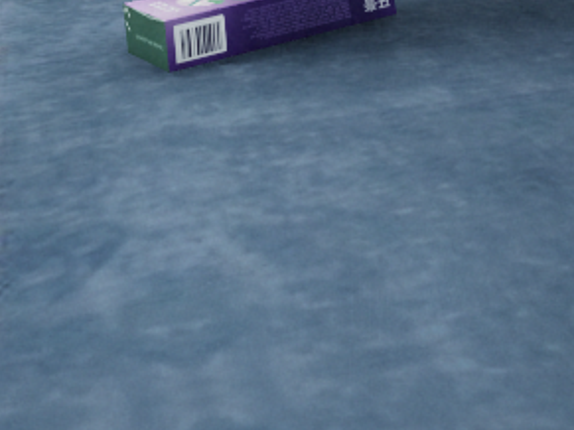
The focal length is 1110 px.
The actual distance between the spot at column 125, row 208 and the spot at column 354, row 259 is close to 11.9cm.
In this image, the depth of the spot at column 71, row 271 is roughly 46.3cm.
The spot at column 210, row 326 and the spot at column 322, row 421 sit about 7.3cm from each other.
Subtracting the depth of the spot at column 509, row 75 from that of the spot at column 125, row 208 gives -14.1cm.
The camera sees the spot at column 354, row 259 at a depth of 46.2cm.
